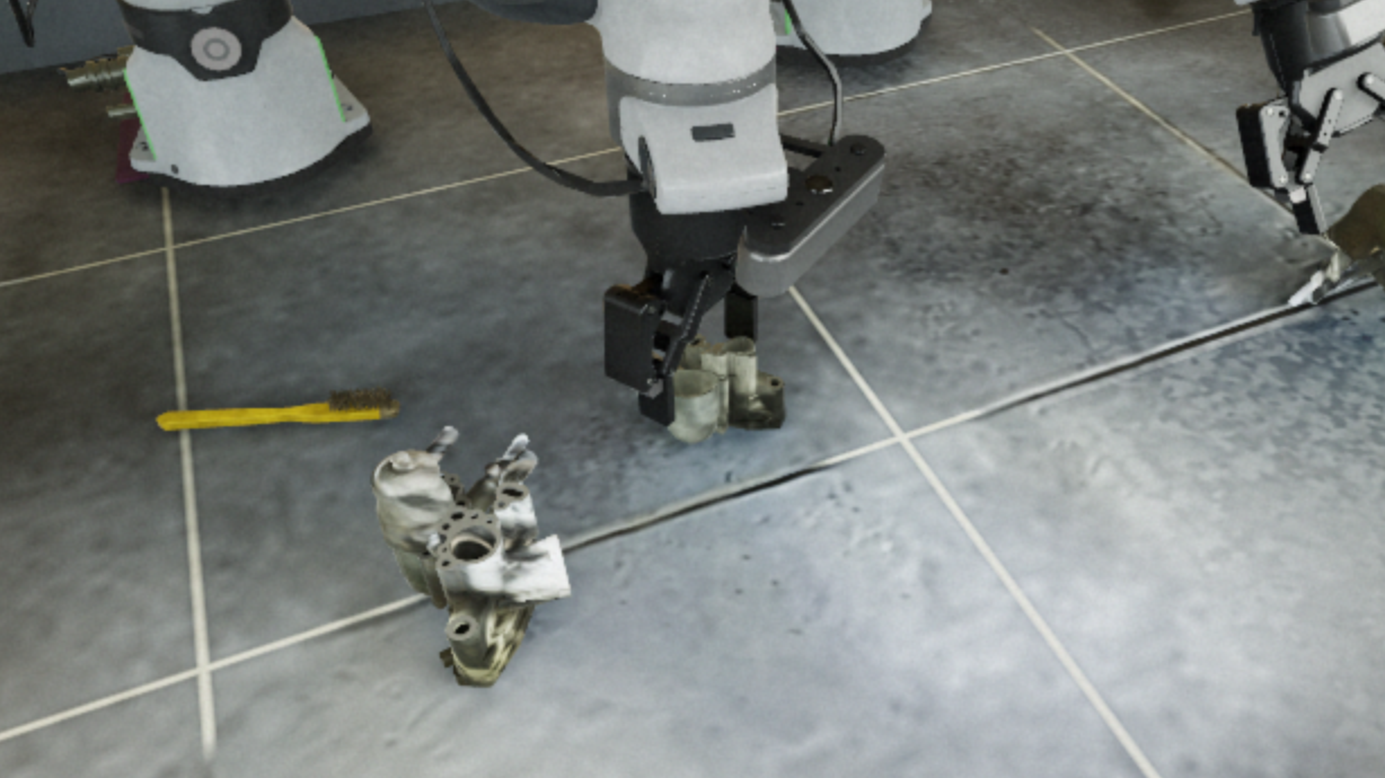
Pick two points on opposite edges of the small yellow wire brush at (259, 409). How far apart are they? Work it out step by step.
Actual size ≈ 15.2 cm
Edge pixels: (158, 416), (399, 401)
Size in pixels = √((399 - 158)² + (416 - 401)²) = 241 px
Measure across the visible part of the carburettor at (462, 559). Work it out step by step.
Actual size ≈ 7.8 cm
Edge pixels: (408, 585), (536, 524)
Size in pixels = √((536 - 408)² + (585 - 524)²) = 142 px
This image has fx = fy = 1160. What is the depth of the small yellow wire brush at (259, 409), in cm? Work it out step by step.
Distance from the camera = focal length · actual size / size in pixels = 1160 · 15.2 / 241 = 73.2 cm
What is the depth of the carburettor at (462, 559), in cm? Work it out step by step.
Distance from the camera = focal length · actual size / size in pixels = 1160 · 7.8 / 142 = 63.7 cm
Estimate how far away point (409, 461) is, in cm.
59.8
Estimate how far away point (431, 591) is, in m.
0.62
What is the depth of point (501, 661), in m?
0.61
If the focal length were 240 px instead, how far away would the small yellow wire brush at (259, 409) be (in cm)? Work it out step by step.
Distance from the camera = focal length · actual size / size in pixels = 240 · 15.2 / 241 = 15.1 cm
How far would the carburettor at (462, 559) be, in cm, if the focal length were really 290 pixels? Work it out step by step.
Distance from the camera = focal length · actual size / size in pixels = 290 · 7.8 / 142 = 15.9 cm
